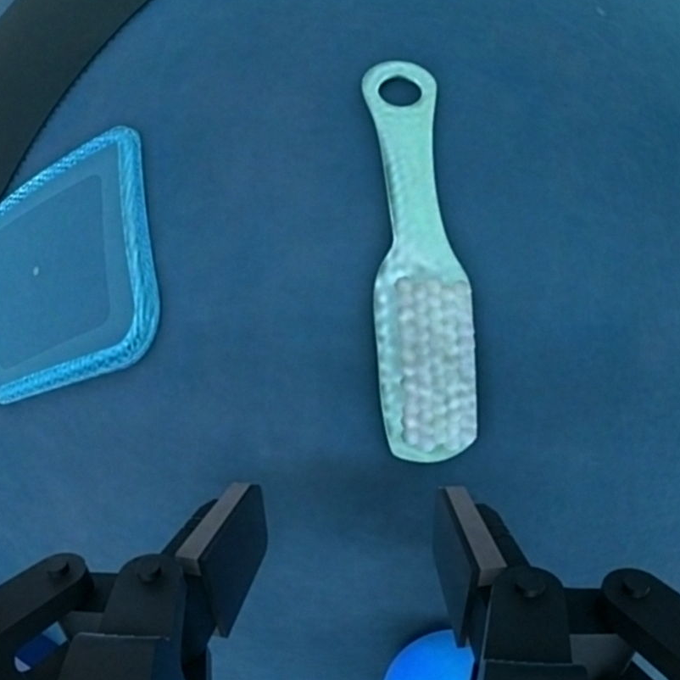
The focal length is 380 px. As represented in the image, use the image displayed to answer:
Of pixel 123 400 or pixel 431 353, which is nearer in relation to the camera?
pixel 431 353

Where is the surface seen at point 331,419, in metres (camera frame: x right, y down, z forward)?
(-0.004, 0.030, 0.140)

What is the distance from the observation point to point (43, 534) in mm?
156

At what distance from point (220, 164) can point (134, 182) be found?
1.57 inches

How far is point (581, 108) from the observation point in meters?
0.13

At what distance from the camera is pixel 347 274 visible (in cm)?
13.9

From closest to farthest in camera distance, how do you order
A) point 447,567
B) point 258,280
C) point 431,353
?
point 447,567 < point 431,353 < point 258,280

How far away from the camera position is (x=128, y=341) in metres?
0.14

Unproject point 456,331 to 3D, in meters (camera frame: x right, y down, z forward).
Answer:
(0.038, -0.003, 0.120)

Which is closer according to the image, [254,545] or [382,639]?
[254,545]

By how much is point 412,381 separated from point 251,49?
17.0cm

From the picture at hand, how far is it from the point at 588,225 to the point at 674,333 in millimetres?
68

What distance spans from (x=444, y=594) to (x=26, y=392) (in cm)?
20.5

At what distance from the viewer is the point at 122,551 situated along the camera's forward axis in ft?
0.49

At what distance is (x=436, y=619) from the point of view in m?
0.14

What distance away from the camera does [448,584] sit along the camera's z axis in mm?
67

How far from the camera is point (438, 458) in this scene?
13.0 cm
